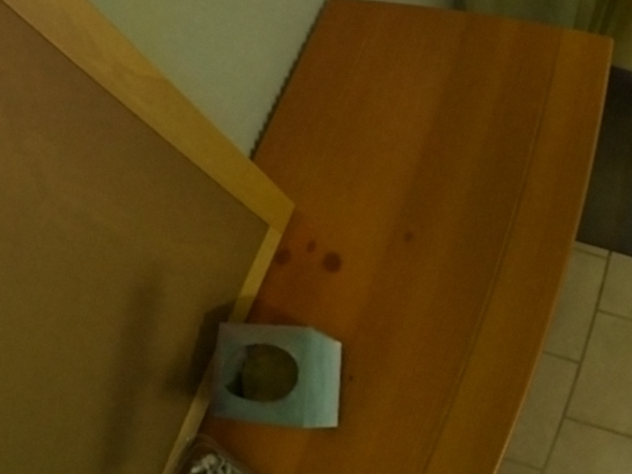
- closer one (point 85,333, point 261,238): point 85,333
- depth gap point 346,121 vs point 190,18 (mm): 179
- distance from point 226,67 to the tissue box at 271,355 (mm): 400
- depth reading for point 226,67 (mm): 746
- point 261,238 / point 314,325 distance (mm): 137
